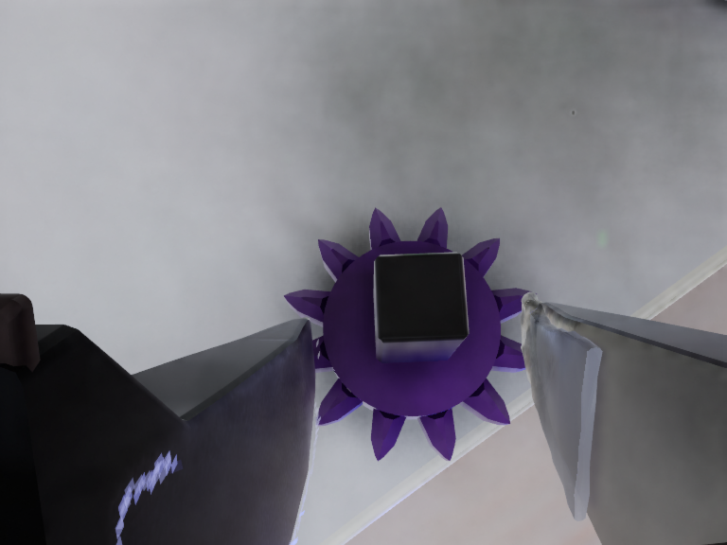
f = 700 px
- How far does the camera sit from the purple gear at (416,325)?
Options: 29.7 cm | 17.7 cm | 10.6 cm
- 10.6 cm
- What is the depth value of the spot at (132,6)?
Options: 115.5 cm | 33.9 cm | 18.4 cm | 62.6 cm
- 18.4 cm
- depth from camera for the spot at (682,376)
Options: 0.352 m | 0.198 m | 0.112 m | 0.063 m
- 0.063 m
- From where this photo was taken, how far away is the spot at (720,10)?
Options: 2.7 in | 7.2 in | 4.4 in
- 7.2 in
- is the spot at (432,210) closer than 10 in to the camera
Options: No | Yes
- Yes
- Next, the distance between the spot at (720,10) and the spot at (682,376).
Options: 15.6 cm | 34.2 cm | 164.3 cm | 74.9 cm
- 15.6 cm
